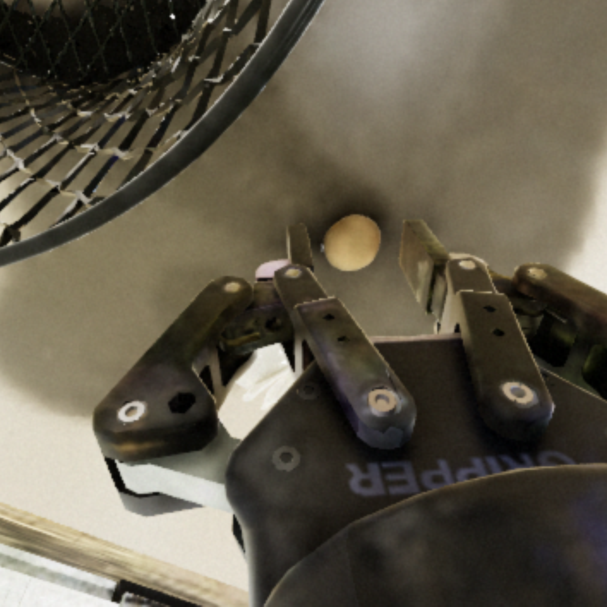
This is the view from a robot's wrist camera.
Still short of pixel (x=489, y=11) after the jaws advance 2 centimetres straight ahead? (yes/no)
no

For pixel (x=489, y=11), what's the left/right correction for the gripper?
4.2 centimetres to the right

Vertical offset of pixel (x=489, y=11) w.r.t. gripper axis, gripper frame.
8.2 centimetres up

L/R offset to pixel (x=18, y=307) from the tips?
14.9 centimetres to the left

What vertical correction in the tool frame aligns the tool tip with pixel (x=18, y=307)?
3.1 centimetres down

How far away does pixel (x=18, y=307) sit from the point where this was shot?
18.6 centimetres

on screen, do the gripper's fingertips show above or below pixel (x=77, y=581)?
above

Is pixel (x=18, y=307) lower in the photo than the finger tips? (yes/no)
yes

